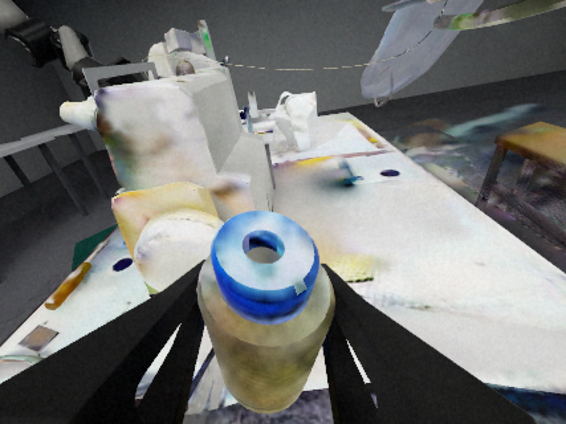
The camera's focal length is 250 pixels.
The distance from the camera to the beige thread cone near <286, 309> is 70 mm.
The distance from the camera to the overlock sewing machine near <158, 145> is 224 mm.
The distance from the camera to the amber handled screwdriver near <52, 301> is 274 mm.
The distance from the camera to the surface at <80, 122> is 219 mm.
The distance from the camera to the surface at <438, 376> is 50 mm.
The distance from the camera to the surface at <139, 211> is 234 mm.
Seen from the camera, the surface at <537, 154> lies at a depth of 1140 mm.
The depth of the surface at <232, 314> is 79 mm.
